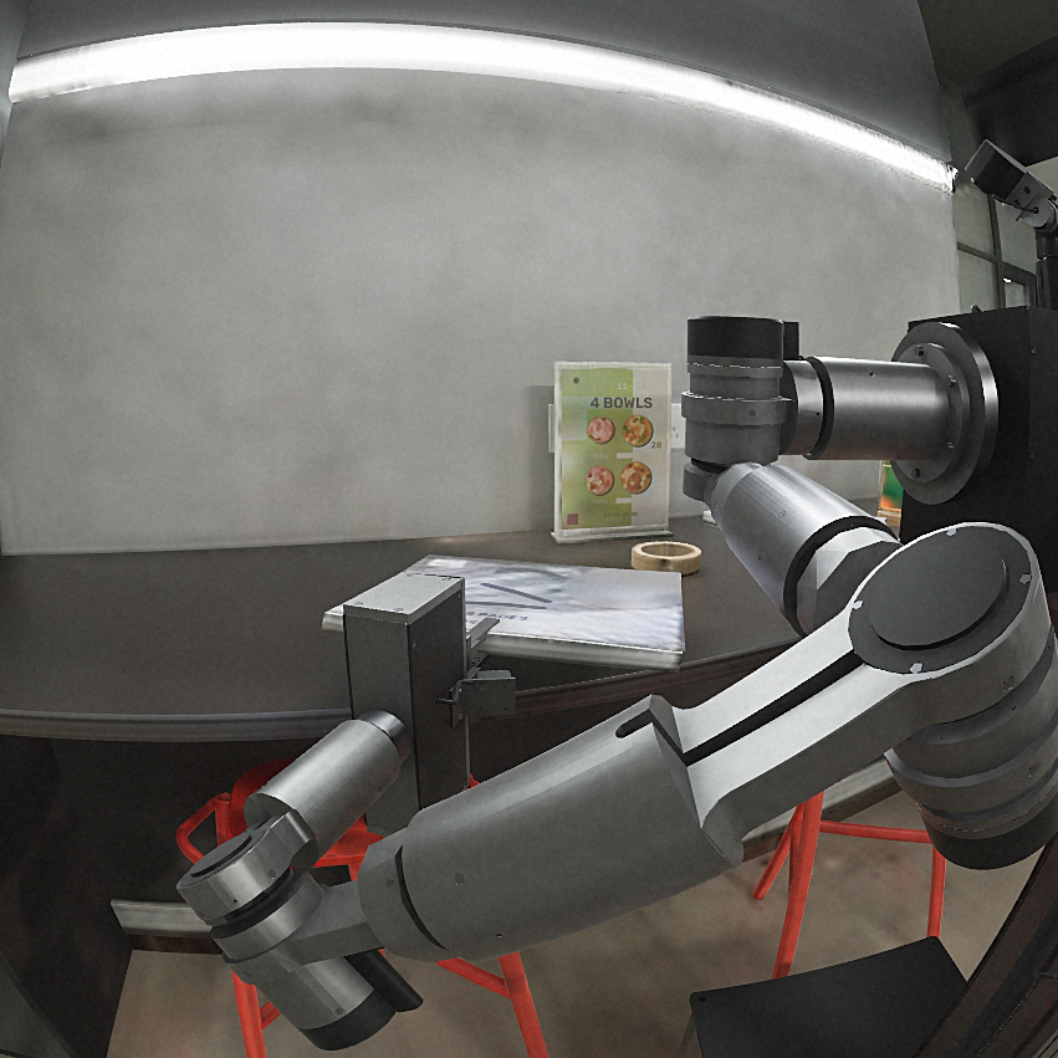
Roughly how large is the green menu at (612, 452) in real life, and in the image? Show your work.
Physical span: about 31.1 cm
Edge pixels: (612, 361), (612, 540)
Apparent span = 540 - 361 = 179 px
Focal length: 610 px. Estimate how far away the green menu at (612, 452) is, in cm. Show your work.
Depth = focal length * physical span / apparent span = 610 * 31.1 / 179 = 106.0 cm
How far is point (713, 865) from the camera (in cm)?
13.2
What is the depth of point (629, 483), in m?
1.06
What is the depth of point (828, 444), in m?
0.41
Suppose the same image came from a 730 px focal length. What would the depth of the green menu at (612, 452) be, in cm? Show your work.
Depth = focal length * physical span / apparent span = 730 * 31.1 / 179 = 126.8 cm
